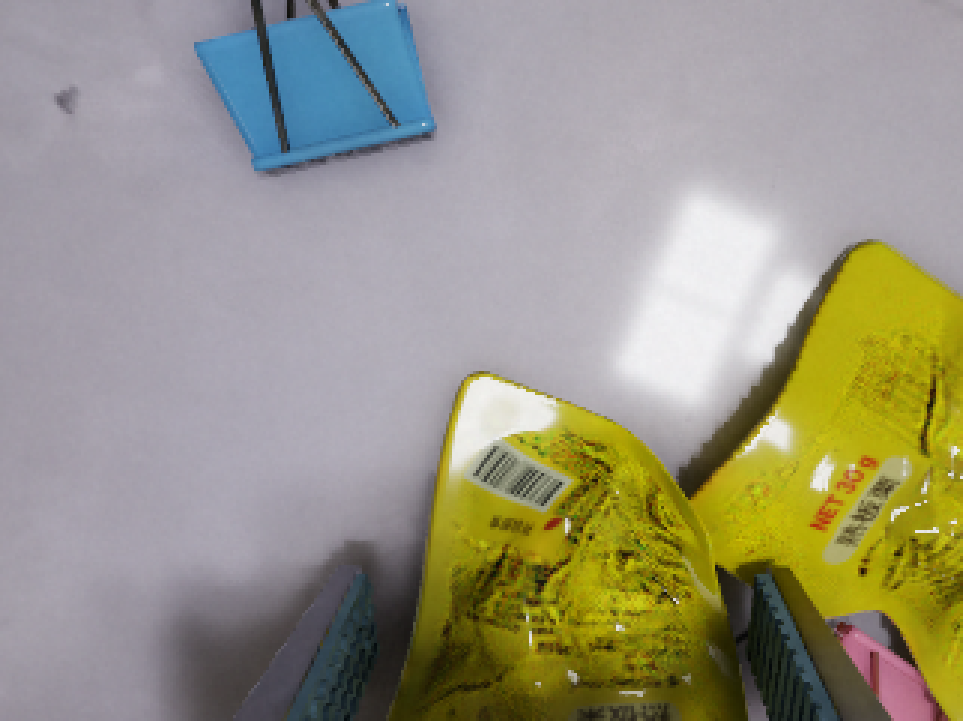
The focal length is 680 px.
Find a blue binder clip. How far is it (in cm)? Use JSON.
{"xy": [369, 97], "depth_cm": 14.2}
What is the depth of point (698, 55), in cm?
14.9
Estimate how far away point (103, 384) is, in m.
0.16
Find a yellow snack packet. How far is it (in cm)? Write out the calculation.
Location: (569, 662)
Edges: (413, 637), (731, 637)
Apparent size = 731 − 413 = 318 px
Actual size ≈ 7.2 cm
Distance = focal length × actual size / apparent size = 680 × 7.2 / 318 = 15.4 cm
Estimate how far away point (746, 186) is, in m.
0.15
